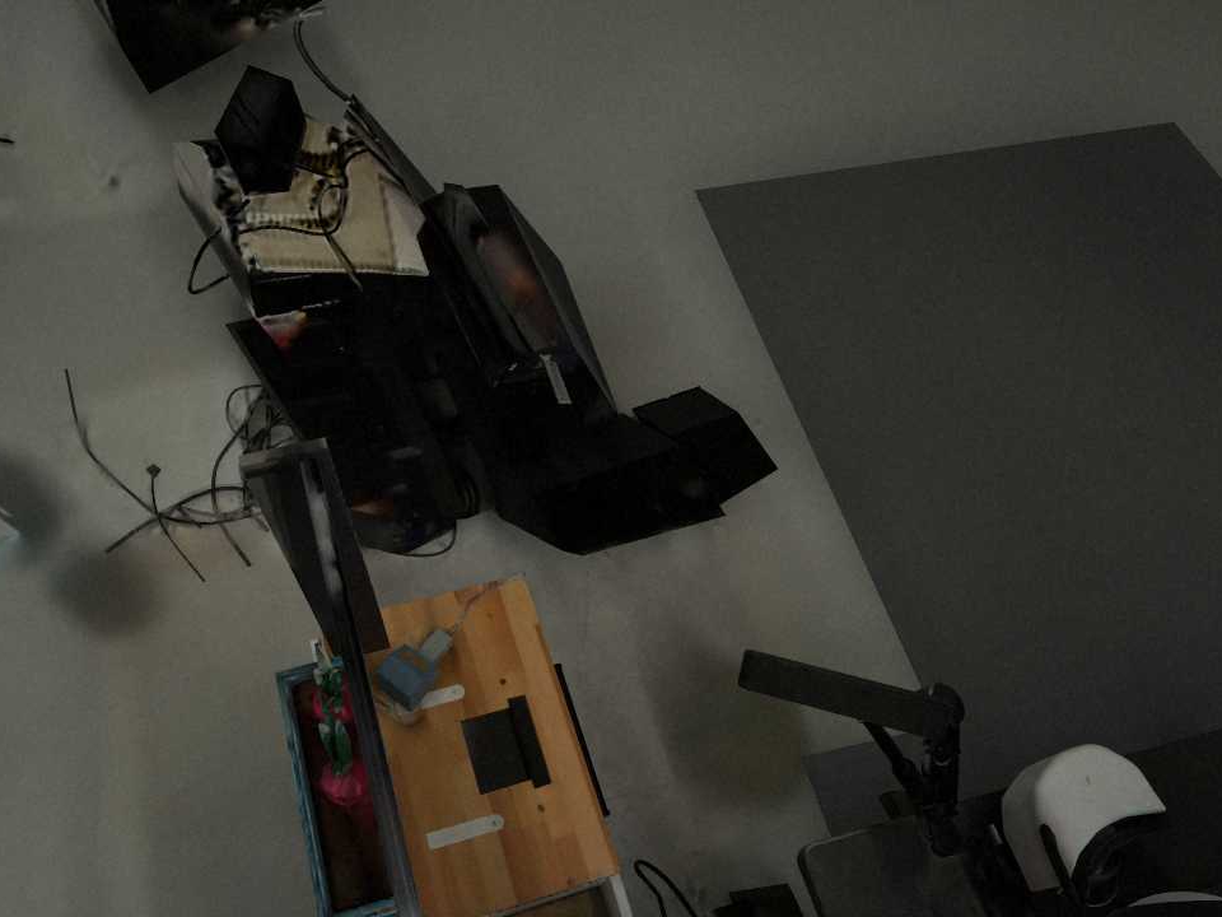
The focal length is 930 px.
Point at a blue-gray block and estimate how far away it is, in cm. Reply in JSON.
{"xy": [411, 669], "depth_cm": 113.9}
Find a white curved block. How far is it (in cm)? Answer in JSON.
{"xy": [1045, 836], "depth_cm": 88.6}
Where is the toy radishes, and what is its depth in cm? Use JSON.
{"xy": [353, 778], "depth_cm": 97.5}
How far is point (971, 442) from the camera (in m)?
2.084
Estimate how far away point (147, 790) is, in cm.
167.7
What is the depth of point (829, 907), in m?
0.960
